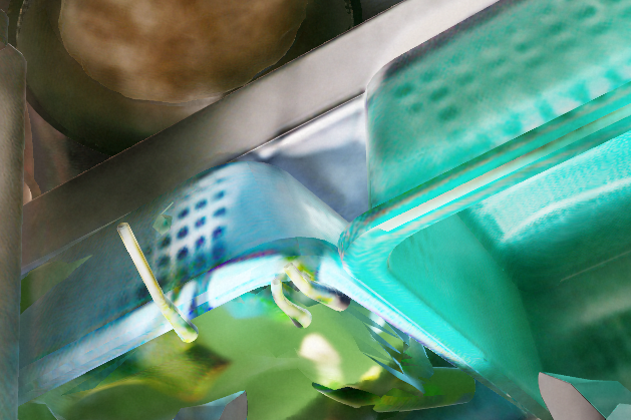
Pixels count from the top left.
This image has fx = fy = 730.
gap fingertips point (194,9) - 44.2 centimeters
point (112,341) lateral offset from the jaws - left: 10.9 centimeters
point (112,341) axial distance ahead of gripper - 6.2 centimeters
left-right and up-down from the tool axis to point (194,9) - left: 14.1 centimeters; up: 19.5 centimeters
